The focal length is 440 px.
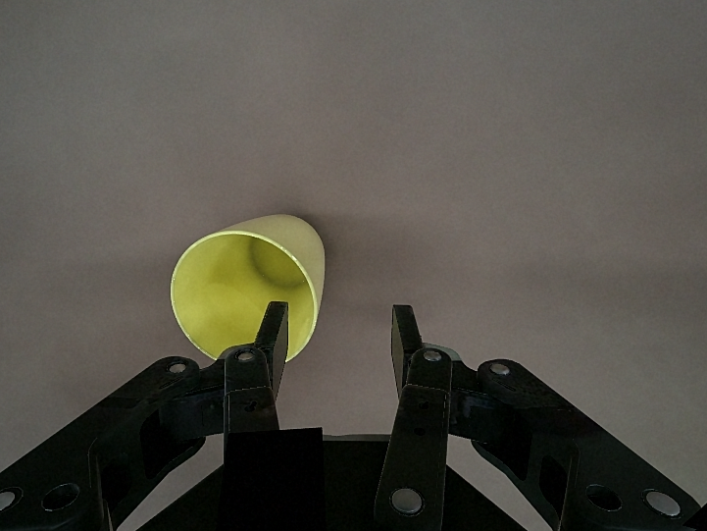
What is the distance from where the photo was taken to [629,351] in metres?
0.299

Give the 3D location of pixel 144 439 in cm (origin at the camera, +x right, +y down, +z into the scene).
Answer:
(-5.7, 4.7, 12.0)

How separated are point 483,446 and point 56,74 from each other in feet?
1.072

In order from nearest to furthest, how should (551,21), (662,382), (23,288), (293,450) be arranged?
(293,450)
(551,21)
(662,382)
(23,288)

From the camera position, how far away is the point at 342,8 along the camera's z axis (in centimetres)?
24.9

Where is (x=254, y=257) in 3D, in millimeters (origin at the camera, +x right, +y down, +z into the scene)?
(-69, -6, 302)

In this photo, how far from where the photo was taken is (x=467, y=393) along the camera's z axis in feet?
0.408

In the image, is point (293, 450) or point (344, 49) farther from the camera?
point (344, 49)

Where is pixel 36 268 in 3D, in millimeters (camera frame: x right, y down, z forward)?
(-241, 2, 329)

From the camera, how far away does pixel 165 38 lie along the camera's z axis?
264 millimetres

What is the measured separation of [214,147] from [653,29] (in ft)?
0.857

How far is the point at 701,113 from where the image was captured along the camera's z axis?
24.7 centimetres

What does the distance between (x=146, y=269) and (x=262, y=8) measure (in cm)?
19.4

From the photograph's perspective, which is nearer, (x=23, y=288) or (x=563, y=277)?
(x=563, y=277)

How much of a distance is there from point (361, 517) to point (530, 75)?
0.249 meters

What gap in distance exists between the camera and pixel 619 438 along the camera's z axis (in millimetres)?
322

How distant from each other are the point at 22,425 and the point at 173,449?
367mm

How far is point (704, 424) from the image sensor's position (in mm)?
310

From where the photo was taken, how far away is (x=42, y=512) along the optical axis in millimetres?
78

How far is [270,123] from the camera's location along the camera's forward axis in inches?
10.81

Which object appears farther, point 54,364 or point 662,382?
point 54,364

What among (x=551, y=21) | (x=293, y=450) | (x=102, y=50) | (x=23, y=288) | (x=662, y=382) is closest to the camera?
(x=293, y=450)

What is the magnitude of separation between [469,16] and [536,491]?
237 millimetres
